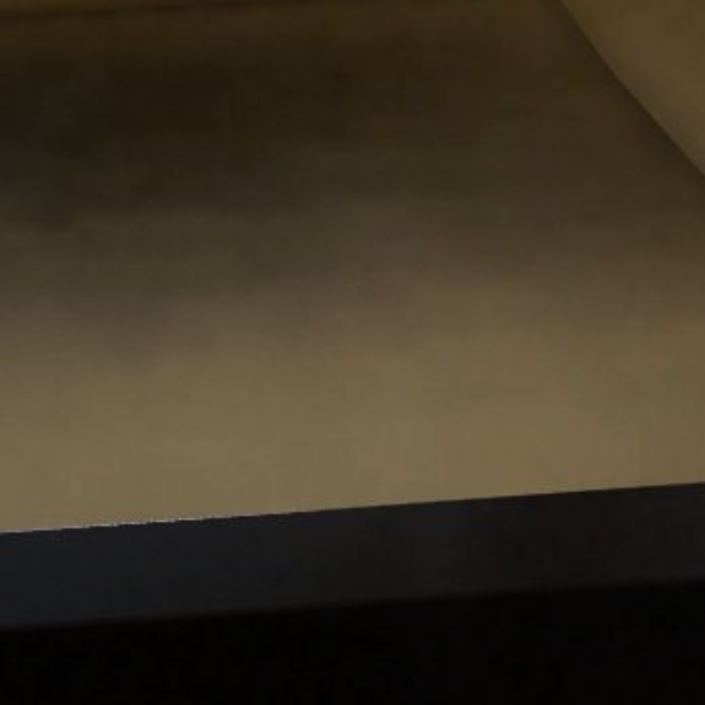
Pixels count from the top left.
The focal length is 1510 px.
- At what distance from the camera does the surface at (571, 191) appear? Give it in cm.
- 35.7 centimeters from the camera.
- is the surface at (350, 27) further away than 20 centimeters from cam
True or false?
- true
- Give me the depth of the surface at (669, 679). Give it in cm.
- Estimated at 10.9 centimeters.
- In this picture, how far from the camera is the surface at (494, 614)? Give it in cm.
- 10.4 centimeters or so.
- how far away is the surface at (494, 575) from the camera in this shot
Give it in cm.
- Close to 10.5 centimeters.
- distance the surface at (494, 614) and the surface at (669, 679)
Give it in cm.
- About 1.4 centimeters.
